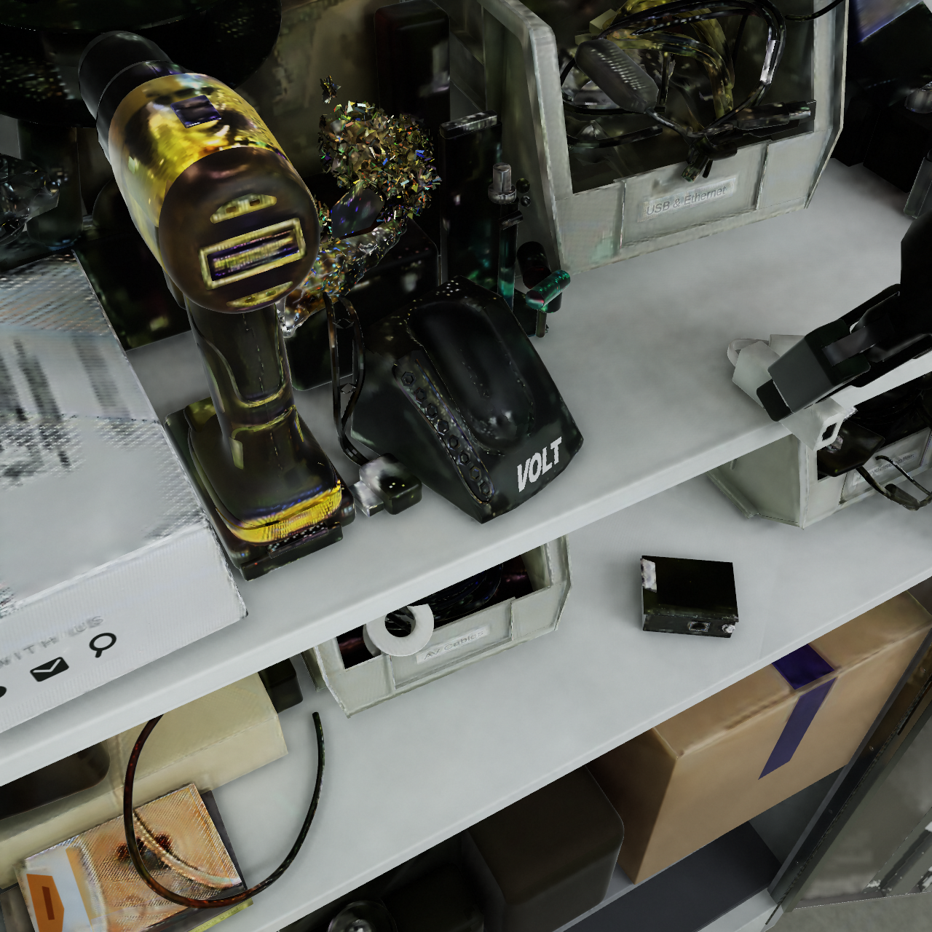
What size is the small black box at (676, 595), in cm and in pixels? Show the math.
True span ~ 8.0 cm
Endpoints: (641, 593), (736, 600)
Span in pixels = sqrt((736 - 641)**2 + (600 - 593)**2) = 95 px
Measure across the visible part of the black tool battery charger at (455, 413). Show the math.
True span ~ 11.9 cm
Endpoints: (394, 311), (513, 509)
Span in pixels = sqrt((513 - 394)**2 + (509 - 311)**2) = 231 px
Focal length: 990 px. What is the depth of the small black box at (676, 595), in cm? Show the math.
Depth = focal length * true span / span in pixels = 990 * 8.0 / 95 = 83.4 cm
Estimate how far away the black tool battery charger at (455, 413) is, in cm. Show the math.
Depth = focal length * true span / span in pixels = 990 * 11.9 / 231 = 51.0 cm
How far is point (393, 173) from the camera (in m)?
0.499
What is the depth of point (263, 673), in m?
0.765
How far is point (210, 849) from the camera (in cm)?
68.9
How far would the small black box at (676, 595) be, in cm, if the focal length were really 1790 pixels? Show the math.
Depth = focal length * true span / span in pixels = 1790 * 8.0 / 95 = 150.7 cm
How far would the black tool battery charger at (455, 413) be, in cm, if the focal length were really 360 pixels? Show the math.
Depth = focal length * true span / span in pixels = 360 * 11.9 / 231 = 18.5 cm
